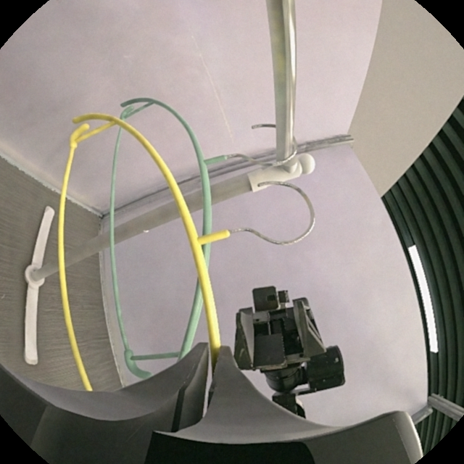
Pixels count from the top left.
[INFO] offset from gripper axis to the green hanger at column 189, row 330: 2.0cm to the left; 1.9cm down
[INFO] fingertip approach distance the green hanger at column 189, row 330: 2.0cm
